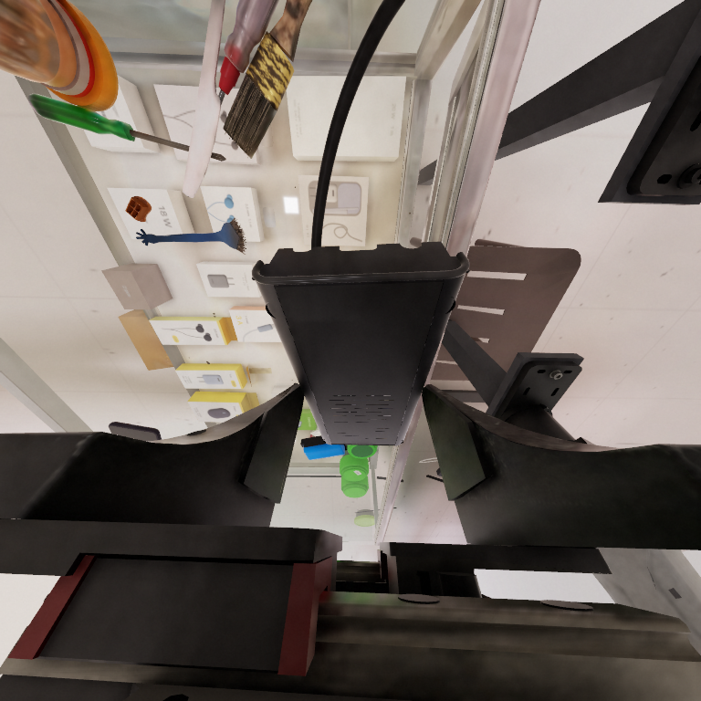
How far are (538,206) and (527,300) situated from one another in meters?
0.551

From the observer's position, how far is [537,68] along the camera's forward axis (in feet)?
2.062

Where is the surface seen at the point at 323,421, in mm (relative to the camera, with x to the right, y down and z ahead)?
(-22, 57, 171)

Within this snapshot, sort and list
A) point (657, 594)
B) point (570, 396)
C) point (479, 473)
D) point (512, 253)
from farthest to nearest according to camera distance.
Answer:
point (570, 396) > point (512, 253) > point (657, 594) > point (479, 473)

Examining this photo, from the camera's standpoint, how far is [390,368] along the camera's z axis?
116 millimetres

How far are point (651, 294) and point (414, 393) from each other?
1659mm

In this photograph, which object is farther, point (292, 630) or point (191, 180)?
point (191, 180)

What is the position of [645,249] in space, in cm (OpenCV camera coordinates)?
(125.3, -42.8, 89.7)

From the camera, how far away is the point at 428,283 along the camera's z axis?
0.078 metres

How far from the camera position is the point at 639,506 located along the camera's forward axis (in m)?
0.036

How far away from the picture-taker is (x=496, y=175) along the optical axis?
762 mm

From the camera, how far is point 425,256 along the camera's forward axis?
86 mm

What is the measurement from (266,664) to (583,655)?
0.035 metres

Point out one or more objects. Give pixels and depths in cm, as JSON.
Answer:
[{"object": "blue brush", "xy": [235, 235], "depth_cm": 20.6}, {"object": "black plastic case", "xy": [347, 328], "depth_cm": 9.5}, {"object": "black hose", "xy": [358, 67], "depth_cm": 13.5}, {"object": "white plastic knife", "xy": [210, 115], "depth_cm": 15.9}, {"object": "paintbrush", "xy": [243, 120], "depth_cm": 16.3}, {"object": "green screwdriver", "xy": [86, 118], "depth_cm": 15.8}]

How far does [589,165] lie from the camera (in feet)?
2.457

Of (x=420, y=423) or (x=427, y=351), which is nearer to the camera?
(x=427, y=351)

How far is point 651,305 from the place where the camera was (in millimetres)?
1031

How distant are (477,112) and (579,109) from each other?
17.6 centimetres
